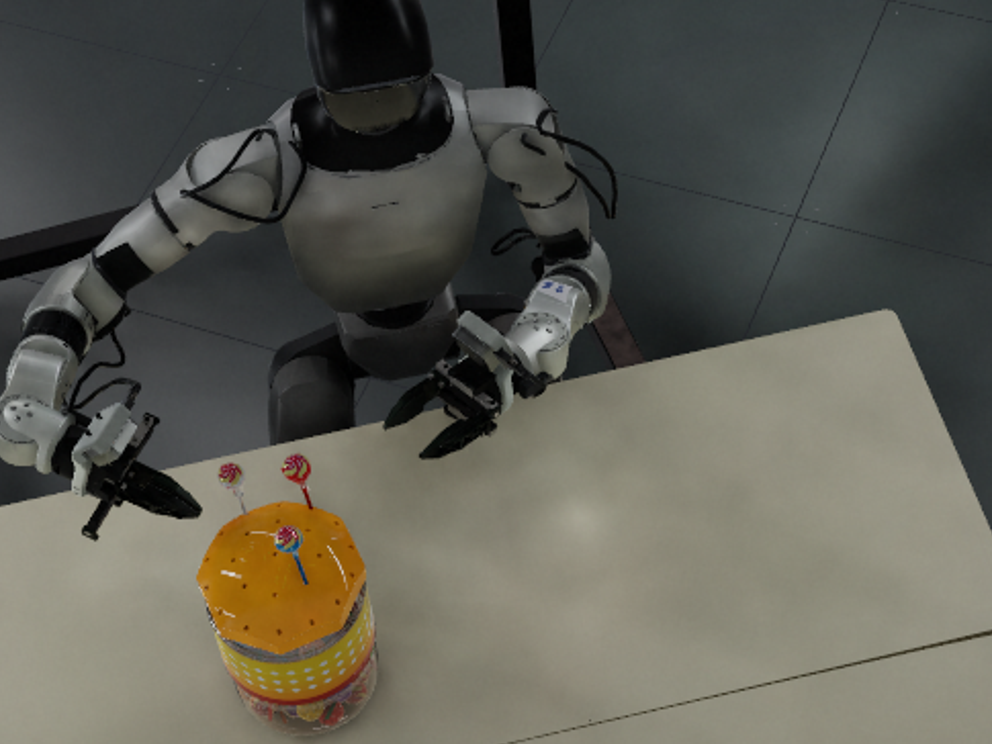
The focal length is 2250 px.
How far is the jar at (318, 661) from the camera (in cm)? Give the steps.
True size ~ 14.3 cm
Edge pixels: (229, 675), (377, 652)
Apparent size = sqrt((377 - 229)**2 + (675 - 652)**2) = 150 px
Depth = focal length * true size / apparent size = 2250 * 14.3 / 150 = 214.5 cm
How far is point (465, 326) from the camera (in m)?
2.057
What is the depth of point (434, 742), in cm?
212.7
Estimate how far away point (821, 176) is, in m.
3.547
